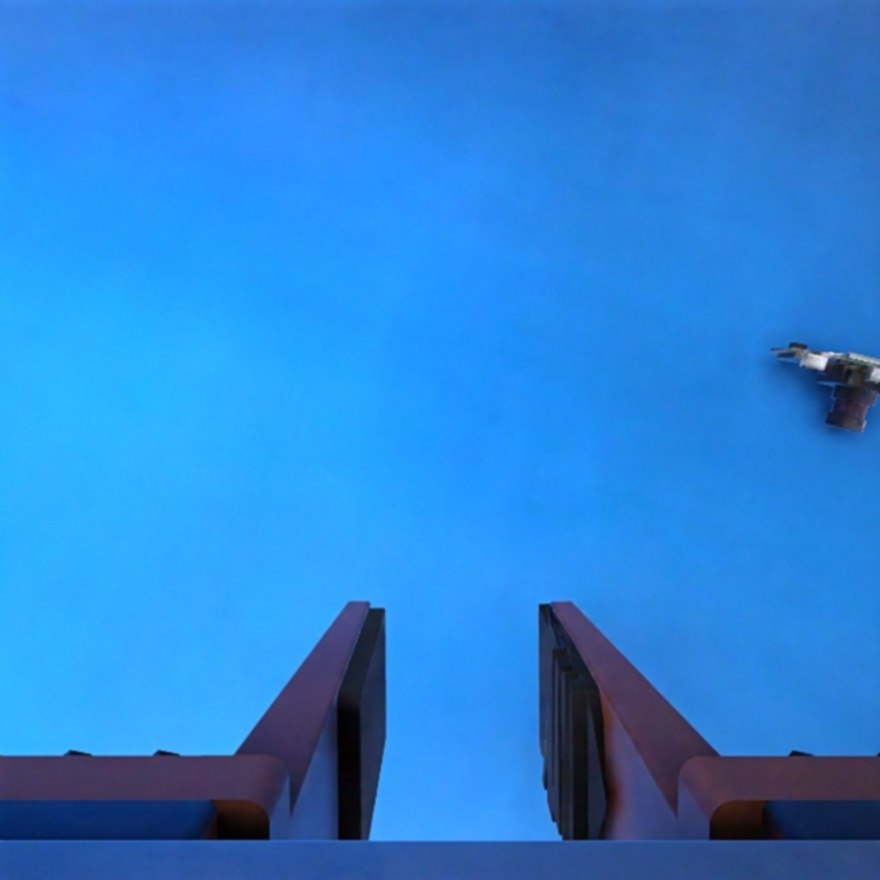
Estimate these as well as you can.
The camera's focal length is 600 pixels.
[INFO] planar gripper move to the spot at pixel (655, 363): 9.2 cm right, then 7.1 cm up
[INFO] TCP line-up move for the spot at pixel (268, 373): 7.9 cm left, then 6.7 cm up
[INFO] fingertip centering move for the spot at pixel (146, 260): 14.3 cm left, then 12.2 cm up
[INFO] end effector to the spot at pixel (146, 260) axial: 17.6 cm
